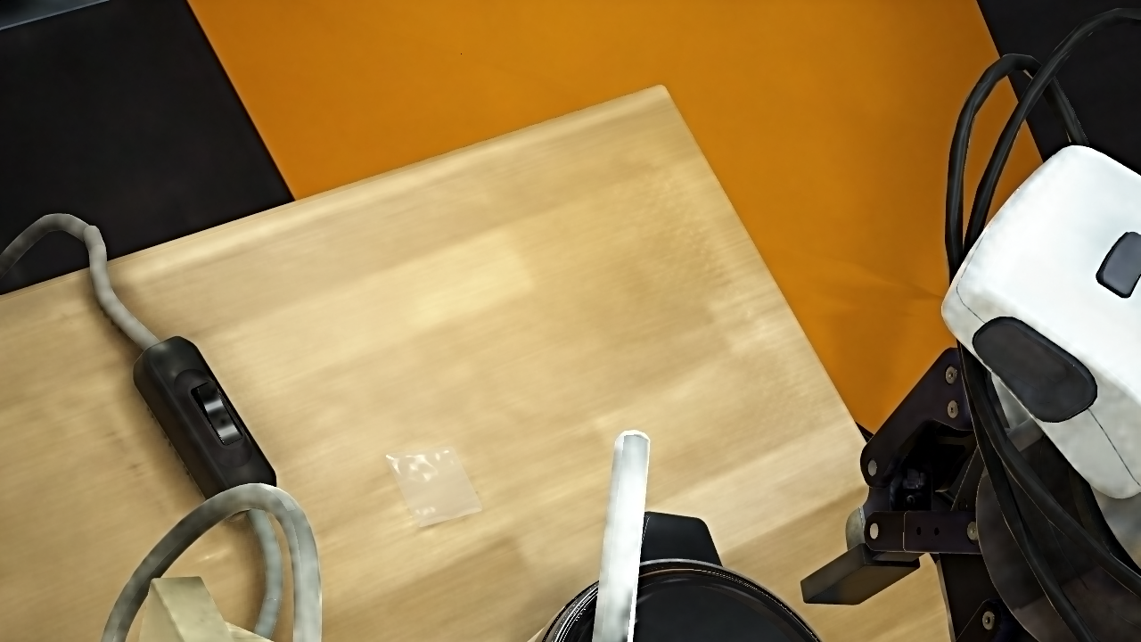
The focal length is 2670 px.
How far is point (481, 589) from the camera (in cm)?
92.8
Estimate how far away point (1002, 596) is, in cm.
70.4
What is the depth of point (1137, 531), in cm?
65.1
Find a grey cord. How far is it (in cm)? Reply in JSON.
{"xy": [266, 543], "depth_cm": 88.4}
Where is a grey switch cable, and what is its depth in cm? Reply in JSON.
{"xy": [97, 275], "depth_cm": 90.1}
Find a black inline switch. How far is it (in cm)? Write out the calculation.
Position in the image: (217, 450)
Opposite edges: (171, 442), (232, 404)
Size in the image = √((232 − 171)² + (442 − 404)²) = 72 px
Physical size ≈ 2.4 cm
Distance from the camera = focal length × physical size / size in the image = 2670 × 2.4 / 72 = 89.0 cm
